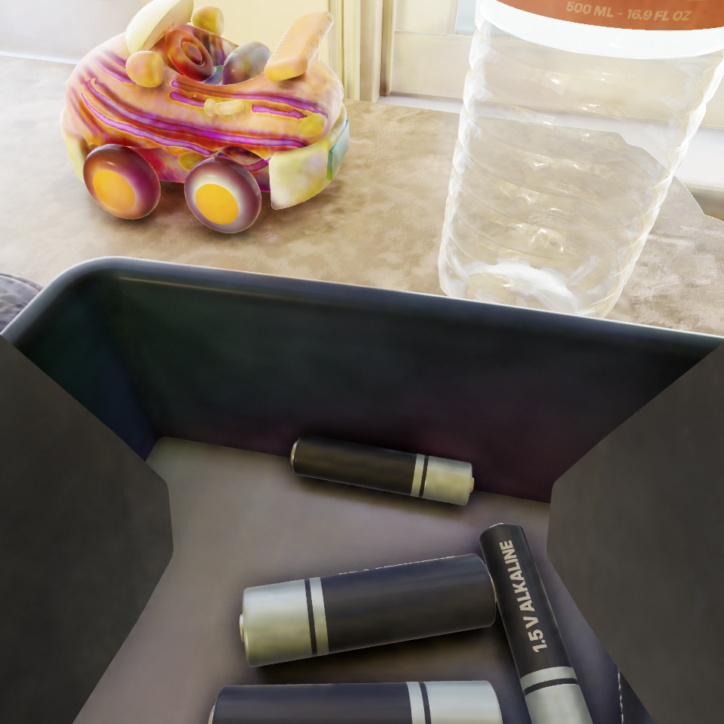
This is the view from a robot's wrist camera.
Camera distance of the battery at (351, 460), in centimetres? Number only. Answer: 13.3
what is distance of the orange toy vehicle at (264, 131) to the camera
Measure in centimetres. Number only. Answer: 20.9
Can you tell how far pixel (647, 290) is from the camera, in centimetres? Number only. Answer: 21.0
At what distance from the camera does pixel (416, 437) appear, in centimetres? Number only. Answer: 13.5
